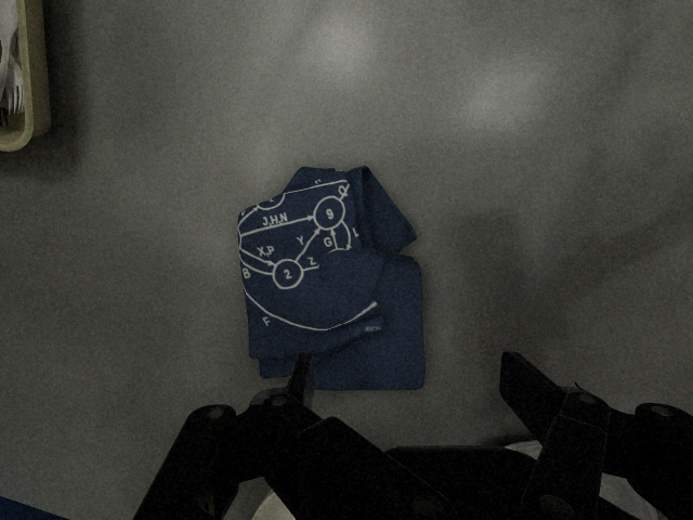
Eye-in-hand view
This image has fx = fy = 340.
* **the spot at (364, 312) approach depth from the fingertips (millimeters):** 152
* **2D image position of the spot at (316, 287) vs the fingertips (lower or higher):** higher
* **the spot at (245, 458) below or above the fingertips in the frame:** below
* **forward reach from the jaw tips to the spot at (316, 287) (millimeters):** 156
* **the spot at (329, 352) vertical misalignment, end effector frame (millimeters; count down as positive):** 70
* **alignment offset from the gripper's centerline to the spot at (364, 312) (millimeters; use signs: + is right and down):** (-10, 26)
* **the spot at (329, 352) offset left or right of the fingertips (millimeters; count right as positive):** -44
